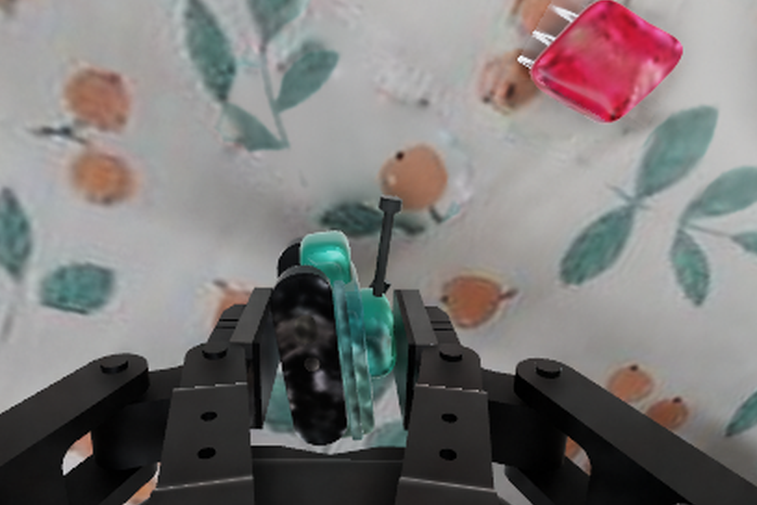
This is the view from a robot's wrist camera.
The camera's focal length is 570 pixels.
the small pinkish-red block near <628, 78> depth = 20 cm.
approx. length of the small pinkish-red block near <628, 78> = 5 cm.
